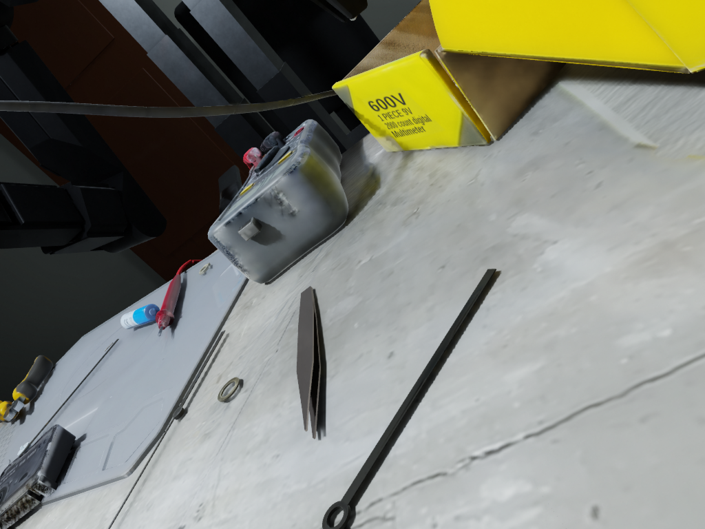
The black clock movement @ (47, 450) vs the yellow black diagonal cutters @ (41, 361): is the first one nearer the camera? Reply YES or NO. YES
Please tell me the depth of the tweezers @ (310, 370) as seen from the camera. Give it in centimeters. 23.4
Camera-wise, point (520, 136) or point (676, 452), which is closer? point (676, 452)
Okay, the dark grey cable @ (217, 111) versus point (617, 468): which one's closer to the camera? point (617, 468)
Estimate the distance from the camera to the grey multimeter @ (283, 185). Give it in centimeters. 32.9
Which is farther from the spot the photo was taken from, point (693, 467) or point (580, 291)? point (580, 291)
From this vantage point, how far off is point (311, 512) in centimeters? 18.2
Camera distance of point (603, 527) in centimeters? 11.9
